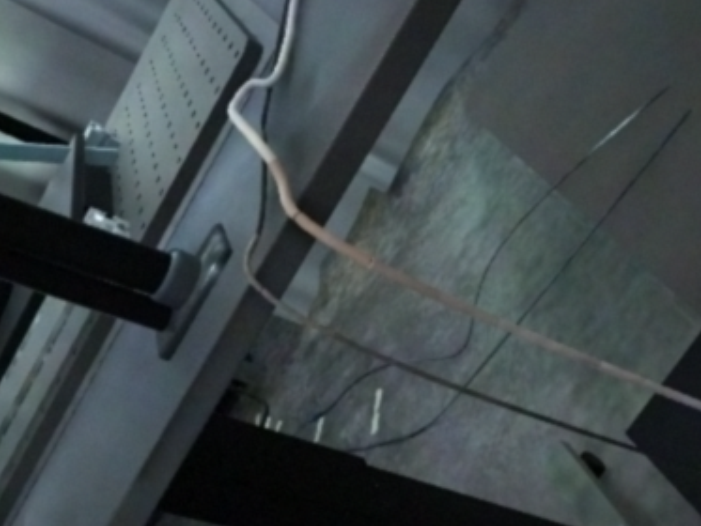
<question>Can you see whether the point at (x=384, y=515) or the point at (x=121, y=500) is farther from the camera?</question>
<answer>The point at (x=384, y=515) is the more distant one.</answer>
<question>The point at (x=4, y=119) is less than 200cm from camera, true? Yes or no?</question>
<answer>Yes</answer>
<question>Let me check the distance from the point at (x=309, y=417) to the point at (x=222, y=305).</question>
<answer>approx 193.8cm</answer>
